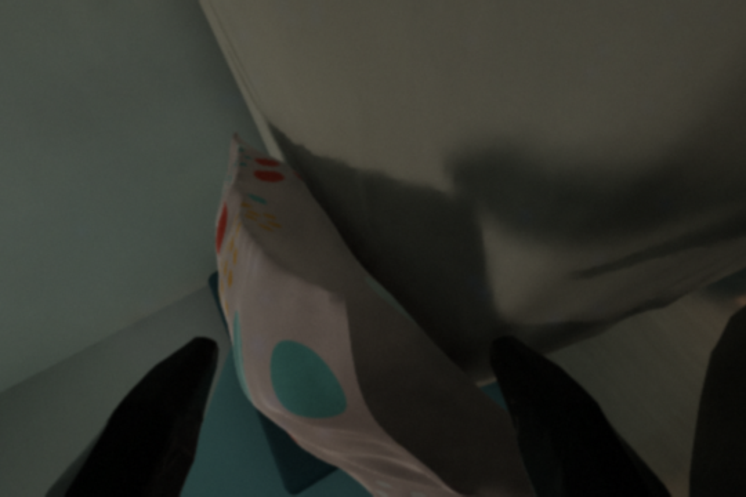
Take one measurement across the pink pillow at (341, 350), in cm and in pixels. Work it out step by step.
True size ≈ 9.5 cm
Edge pixels: (267, 416), (397, 302)
Size in the image = sqrt((397 - 267)^2 + (416 - 302)^2) = 173 px
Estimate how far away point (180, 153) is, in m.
1.049
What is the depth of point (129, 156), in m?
0.979
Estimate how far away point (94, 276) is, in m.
1.265
